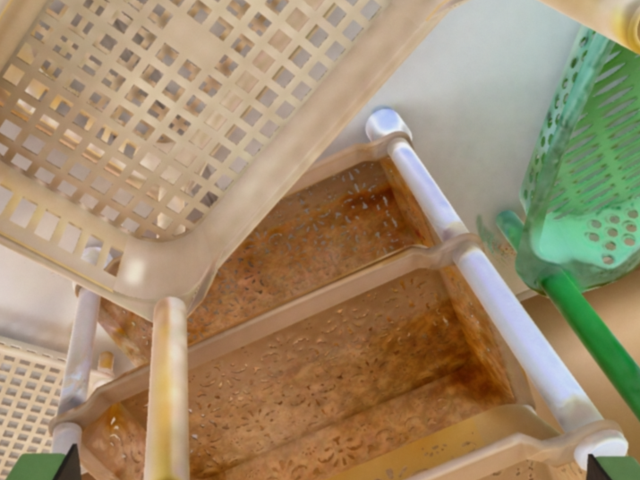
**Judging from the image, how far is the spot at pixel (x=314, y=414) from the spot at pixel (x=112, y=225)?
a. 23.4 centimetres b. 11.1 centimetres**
a

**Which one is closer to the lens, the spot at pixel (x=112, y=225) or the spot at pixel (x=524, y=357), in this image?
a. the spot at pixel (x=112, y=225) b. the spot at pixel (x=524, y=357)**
b

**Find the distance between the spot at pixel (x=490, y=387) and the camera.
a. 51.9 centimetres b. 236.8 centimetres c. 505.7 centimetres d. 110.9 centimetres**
a

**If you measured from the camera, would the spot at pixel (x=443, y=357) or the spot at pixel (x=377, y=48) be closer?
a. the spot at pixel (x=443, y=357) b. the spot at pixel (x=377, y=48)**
b

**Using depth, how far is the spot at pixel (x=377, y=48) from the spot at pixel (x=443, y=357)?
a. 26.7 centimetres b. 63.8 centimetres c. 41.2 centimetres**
a

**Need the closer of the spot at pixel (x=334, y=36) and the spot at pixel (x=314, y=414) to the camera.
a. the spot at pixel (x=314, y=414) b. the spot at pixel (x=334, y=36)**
b

